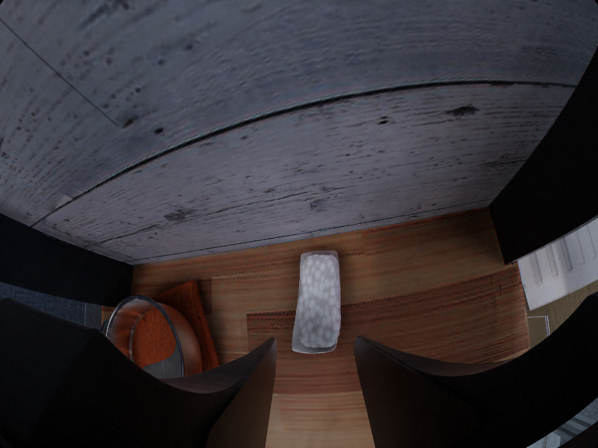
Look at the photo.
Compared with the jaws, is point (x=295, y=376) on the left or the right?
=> Pretty sure it's left.
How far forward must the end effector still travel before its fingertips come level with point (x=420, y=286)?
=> It's 1.5 in.
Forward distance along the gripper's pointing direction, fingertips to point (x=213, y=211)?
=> 1.7 in.
